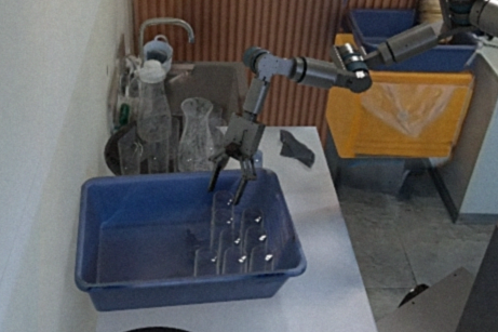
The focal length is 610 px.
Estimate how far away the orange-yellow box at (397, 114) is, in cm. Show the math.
Real size ≈ 63.2 cm
Opposite edges: (327, 119), (462, 110)
Apparent size = √((462 - 327)² + (119 - 110)²) = 135 px
Depth = focal length · real size / apparent size = 610 · 63.2 / 135 = 285.6 cm
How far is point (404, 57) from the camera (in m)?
1.66
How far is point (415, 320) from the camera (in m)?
2.06
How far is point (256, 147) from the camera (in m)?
1.53
